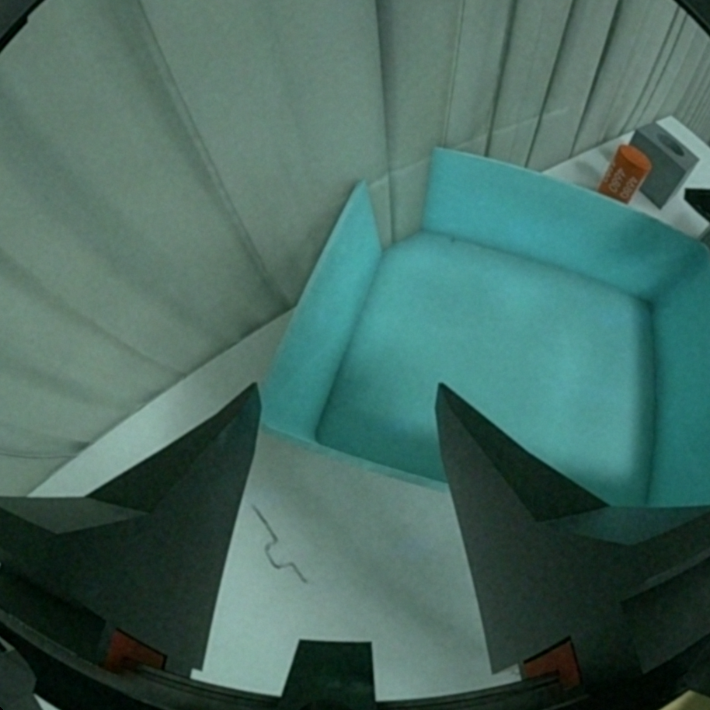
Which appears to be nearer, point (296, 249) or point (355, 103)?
point (355, 103)

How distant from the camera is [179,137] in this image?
14.0 centimetres

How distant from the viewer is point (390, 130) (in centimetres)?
21.4

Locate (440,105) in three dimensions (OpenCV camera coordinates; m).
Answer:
(0.063, -0.184, 0.208)

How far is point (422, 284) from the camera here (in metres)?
0.308

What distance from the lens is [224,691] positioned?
3.3 centimetres

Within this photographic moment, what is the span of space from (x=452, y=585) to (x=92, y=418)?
33.2 cm

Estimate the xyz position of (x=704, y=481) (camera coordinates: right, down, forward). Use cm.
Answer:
(25.5, 9.5, 15.4)

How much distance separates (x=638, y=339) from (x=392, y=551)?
0.298m

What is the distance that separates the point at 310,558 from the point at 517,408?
19.8 cm

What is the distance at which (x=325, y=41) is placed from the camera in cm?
13.1

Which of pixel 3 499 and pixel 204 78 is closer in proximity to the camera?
pixel 3 499

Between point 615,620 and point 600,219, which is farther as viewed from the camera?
point 600,219

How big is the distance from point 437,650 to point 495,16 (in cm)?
46.4

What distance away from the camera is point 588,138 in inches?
14.00

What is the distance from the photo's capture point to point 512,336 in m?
0.282

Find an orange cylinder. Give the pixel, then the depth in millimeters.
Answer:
[625, 169], 274 millimeters

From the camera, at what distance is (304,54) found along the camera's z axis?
13.3cm
